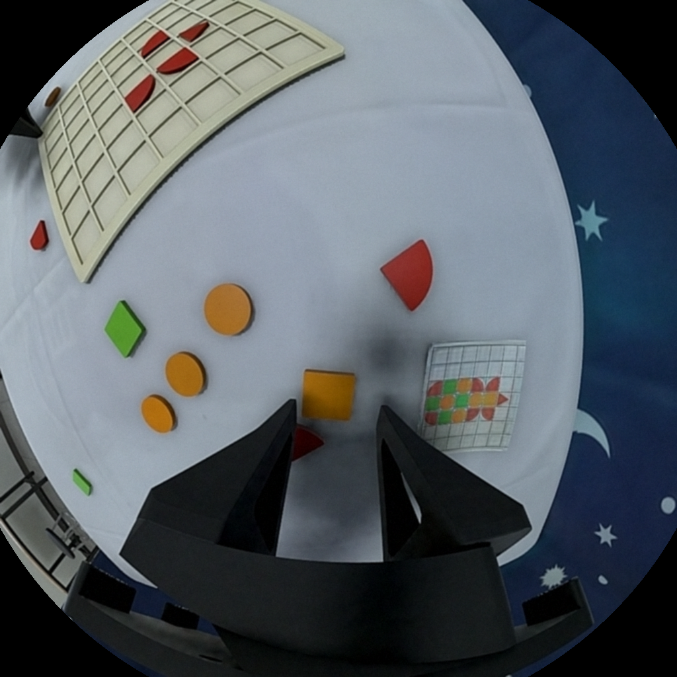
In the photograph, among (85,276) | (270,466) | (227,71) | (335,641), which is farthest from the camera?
(85,276)

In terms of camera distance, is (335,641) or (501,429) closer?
(335,641)

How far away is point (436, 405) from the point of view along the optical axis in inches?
5.46

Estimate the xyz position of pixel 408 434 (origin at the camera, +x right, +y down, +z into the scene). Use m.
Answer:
(0.023, 0.031, 0.081)

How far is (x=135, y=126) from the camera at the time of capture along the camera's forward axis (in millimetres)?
97

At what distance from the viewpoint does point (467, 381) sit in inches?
5.38

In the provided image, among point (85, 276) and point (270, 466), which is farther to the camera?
point (85, 276)

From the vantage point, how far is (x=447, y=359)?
13.2 cm

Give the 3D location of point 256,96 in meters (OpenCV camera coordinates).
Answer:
(-0.044, -0.130, 0.097)

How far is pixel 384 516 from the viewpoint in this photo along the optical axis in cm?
8.4

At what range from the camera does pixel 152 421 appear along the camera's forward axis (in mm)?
136

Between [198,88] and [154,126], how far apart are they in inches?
1.38

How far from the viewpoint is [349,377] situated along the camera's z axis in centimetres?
13.0

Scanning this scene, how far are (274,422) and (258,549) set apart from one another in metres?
0.042

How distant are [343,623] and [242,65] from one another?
22.6 cm

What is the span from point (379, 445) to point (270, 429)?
0.160ft

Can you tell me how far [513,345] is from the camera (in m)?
0.131
